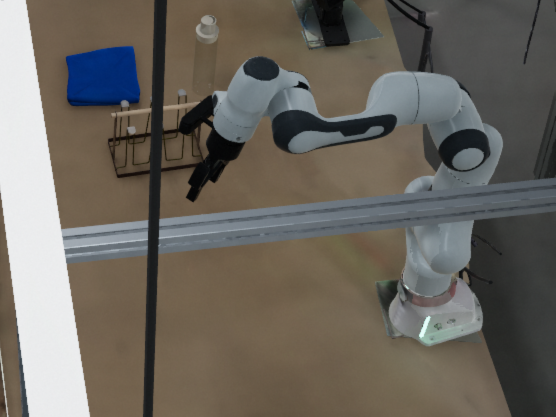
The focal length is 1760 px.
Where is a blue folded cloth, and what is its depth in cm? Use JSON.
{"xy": [101, 83], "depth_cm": 466.0}
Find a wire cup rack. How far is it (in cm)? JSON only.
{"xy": [114, 140], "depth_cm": 445.3}
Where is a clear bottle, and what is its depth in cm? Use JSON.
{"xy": [207, 79], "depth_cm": 463.5}
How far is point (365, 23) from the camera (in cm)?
490.6
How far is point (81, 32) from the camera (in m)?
4.82
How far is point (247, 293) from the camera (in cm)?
424.8
